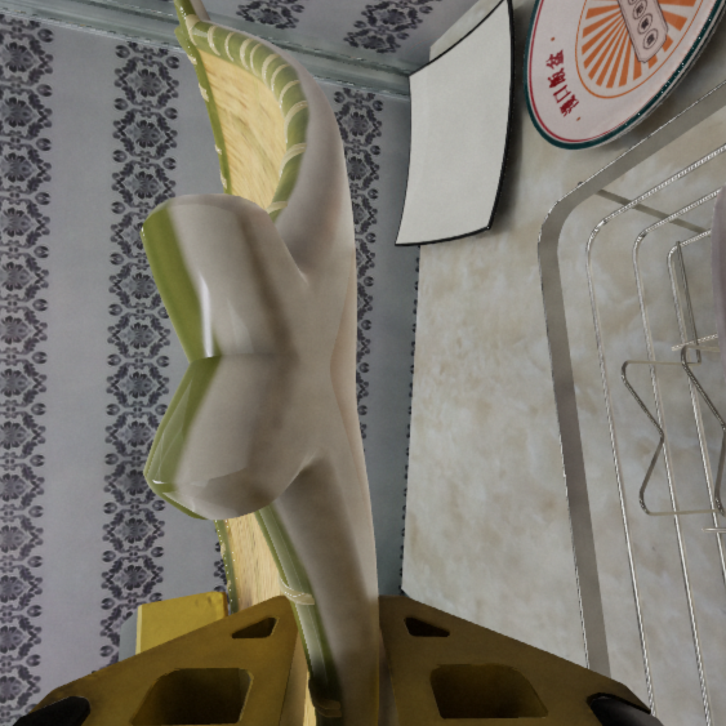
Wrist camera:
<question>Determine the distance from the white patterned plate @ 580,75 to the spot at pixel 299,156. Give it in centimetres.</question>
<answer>47.6 cm</answer>
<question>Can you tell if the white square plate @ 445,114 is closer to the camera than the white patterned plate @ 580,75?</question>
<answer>nope</answer>
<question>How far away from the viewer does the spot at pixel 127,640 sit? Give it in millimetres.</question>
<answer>229 mm</answer>
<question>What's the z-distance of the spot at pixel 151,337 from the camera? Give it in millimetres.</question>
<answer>695 mm</answer>
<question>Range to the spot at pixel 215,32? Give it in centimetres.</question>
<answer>17.6 cm</answer>
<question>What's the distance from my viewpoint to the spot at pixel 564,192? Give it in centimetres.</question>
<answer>49.5 cm</answer>
